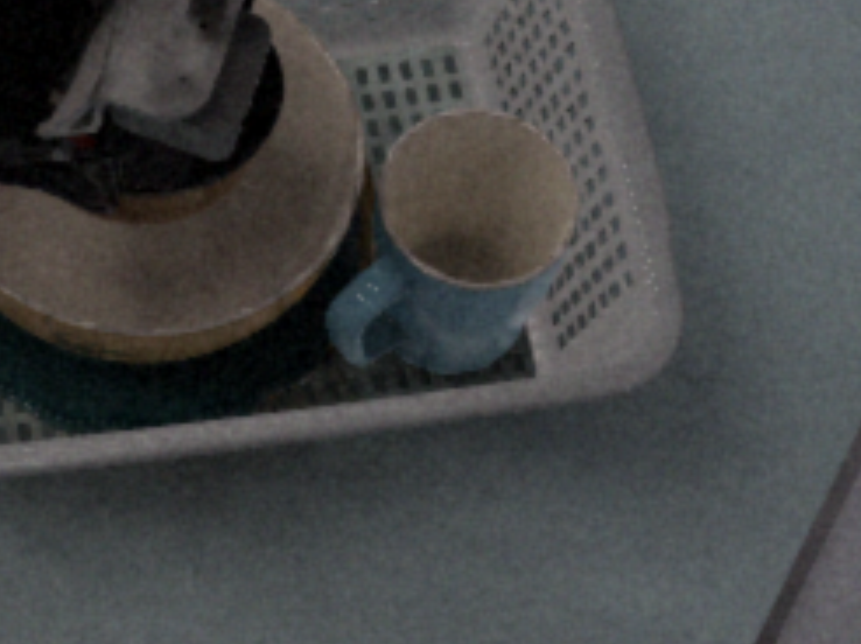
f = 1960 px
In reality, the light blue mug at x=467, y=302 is 7.8 cm wide.
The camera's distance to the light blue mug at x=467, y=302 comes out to 79.8 cm.
